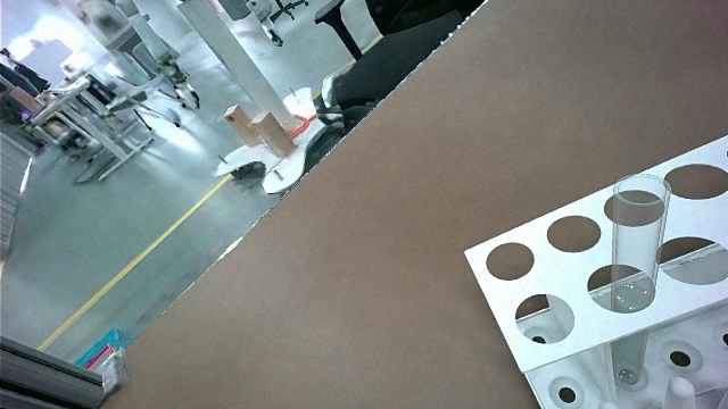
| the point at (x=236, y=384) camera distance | 336 mm. |
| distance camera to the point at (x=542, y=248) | 182 mm. |
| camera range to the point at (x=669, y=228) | 159 mm. |
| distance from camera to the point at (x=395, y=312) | 309 mm. |
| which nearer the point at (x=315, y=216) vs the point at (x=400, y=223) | The point at (x=400, y=223). |
